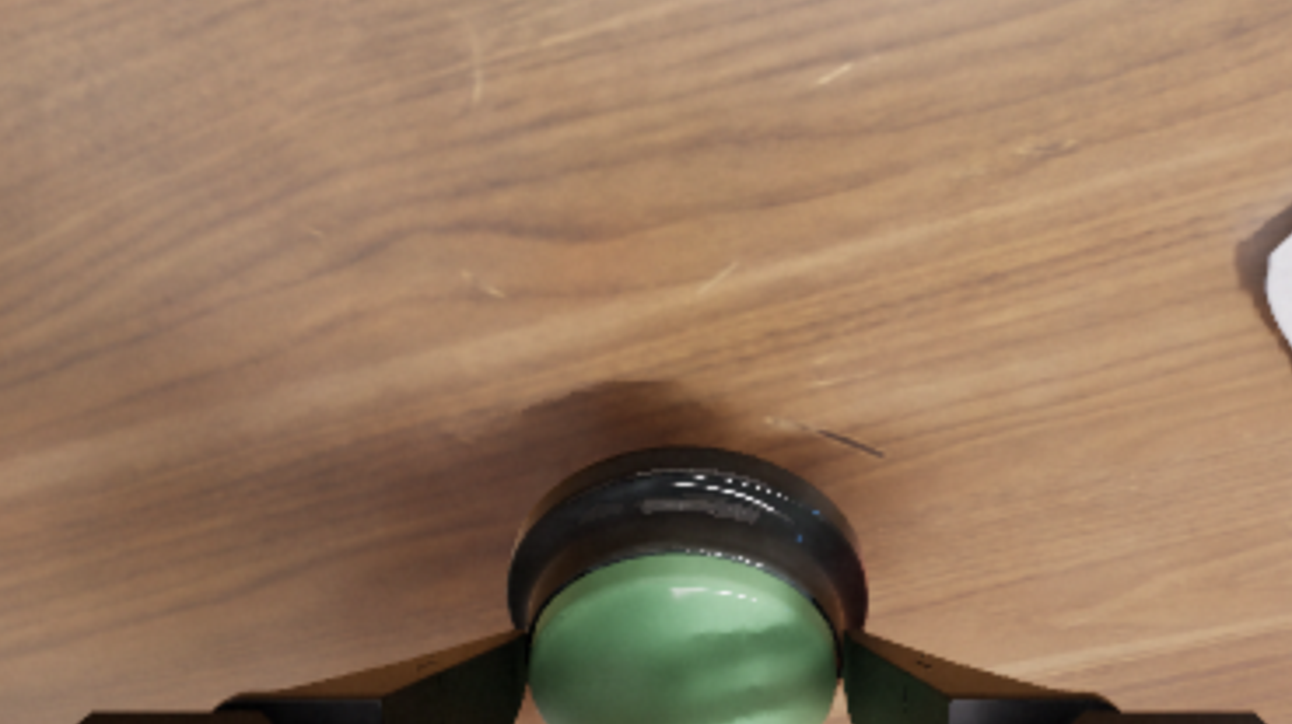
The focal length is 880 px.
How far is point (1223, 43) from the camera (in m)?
0.20
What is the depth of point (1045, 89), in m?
0.21
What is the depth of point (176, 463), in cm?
27.0
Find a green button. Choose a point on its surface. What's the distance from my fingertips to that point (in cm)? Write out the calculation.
Where the fingertips would meet: pixel (691, 645), depth ≈ 21.1 cm
Green button: pixel (663, 550), depth ≈ 18.4 cm
Forward = object depth − fingertip depth = 18.4 − 21.1 = -2.7 cm
Right of the fingertips ≈ -0.5 cm
Down from the fingertips ≈ -2.8 cm
Distance = √(forward² + right² + down²) = √((-2.7)² + (-0.5)² + (-2.8)²) = 3.9 cm
